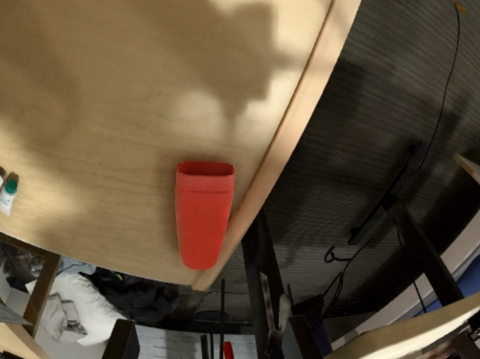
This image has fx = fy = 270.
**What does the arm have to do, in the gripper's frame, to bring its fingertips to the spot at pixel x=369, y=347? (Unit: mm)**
Estimate: 151 mm right, 115 mm down and 52 mm forward.

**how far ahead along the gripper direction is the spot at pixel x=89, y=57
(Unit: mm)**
Around 72 mm to go.

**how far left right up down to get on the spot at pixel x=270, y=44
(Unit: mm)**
37 mm right and 134 mm up, roughly.

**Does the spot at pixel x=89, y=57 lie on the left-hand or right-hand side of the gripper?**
I'm going with left.

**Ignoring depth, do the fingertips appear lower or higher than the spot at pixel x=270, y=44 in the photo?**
In the photo, the fingertips appear lower than the spot at pixel x=270, y=44.

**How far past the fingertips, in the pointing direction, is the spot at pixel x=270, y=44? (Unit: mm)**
71 mm forward.

